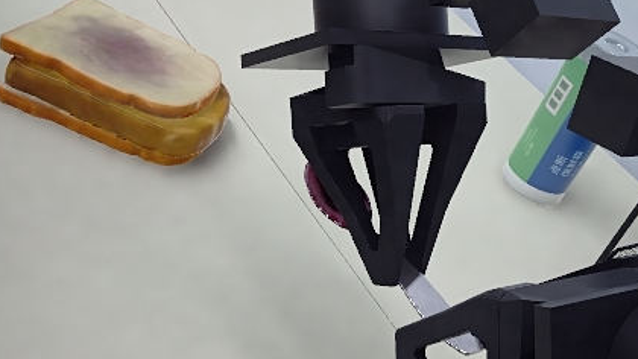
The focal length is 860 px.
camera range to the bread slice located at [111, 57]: 24.9 in
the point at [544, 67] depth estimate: 38.2 in
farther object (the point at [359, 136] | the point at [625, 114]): the point at [359, 136]
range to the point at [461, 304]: 11.4 in
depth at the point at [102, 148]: 24.1 in
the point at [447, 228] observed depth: 26.7 in
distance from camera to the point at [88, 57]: 24.5 in
